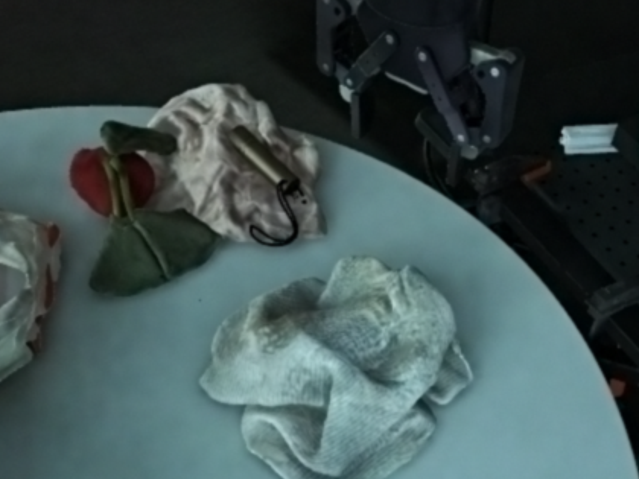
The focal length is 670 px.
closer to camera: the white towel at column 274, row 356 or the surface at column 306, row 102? white towel at column 274, row 356
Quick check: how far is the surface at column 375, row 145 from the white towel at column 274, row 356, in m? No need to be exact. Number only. 1.7
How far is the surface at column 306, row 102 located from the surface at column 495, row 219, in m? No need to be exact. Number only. 1.6
